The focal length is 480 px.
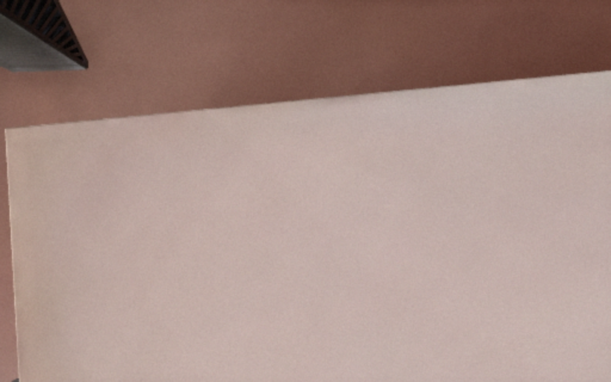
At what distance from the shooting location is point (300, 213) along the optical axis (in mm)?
91

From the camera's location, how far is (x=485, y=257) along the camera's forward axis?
0.090m

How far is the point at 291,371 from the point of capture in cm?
9.0

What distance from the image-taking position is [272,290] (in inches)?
3.57

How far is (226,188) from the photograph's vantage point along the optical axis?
92 mm

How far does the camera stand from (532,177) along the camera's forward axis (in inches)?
3.55

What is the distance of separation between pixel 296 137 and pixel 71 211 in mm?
46

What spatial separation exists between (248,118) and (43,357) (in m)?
0.060

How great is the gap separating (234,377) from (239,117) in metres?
0.049

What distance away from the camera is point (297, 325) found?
90 millimetres

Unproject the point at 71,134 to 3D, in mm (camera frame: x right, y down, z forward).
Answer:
(-46, -11, 94)

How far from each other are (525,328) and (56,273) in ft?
0.292

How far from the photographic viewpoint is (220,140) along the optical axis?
93 millimetres

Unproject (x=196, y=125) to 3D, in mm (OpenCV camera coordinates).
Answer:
(-21, -13, 93)

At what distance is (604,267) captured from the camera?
0.089 m

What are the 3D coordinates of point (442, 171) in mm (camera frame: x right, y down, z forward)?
(26, -4, 91)
